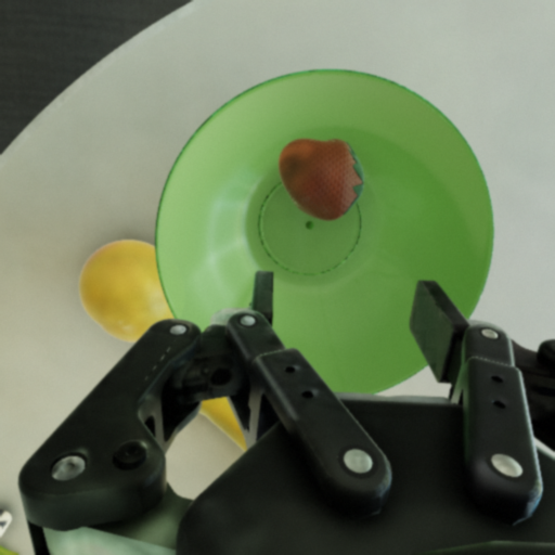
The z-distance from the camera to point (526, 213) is 11.0 inches.
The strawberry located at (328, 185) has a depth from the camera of 9.1 inches.
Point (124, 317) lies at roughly 9.3 inches from the camera.
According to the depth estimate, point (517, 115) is 10.4 inches from the camera.
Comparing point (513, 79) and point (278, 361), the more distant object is point (513, 79).
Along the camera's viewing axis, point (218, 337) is 4.9 inches out.
